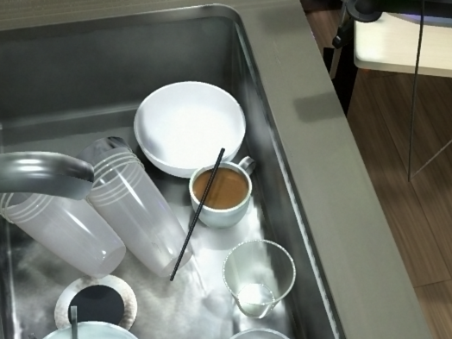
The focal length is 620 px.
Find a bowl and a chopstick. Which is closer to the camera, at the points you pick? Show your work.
Bowl: pixel (164, 121), depth ≈ 99.7 cm
Chopstick: pixel (219, 159), depth ≈ 90.4 cm
Comparison: 90.4 < 99.7
Closer: chopstick
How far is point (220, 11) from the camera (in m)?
0.90
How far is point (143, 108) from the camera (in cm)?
95.4
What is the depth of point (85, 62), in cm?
92.7
